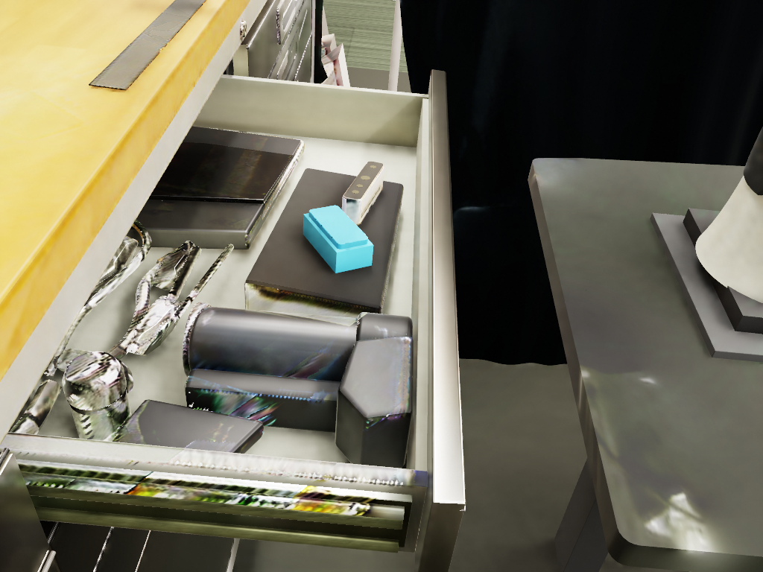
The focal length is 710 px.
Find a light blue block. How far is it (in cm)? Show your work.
Location: (339, 233)
Edges: (319, 254), (356, 224)
Span in the image = sqrt((356 - 319)**2 + (254 - 224)**2) = 48 px
Physical span ~ 3.8 cm
Distance = focal length * physical span / span in the image = 710 * 3.8 / 48 = 56.2 cm
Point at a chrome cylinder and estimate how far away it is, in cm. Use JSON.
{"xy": [91, 375], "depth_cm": 42.7}
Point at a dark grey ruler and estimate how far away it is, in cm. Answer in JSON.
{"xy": [138, 54], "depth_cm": 54.5}
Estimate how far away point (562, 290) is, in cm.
66.9
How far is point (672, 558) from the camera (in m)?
0.469
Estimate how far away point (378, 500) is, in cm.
37.9
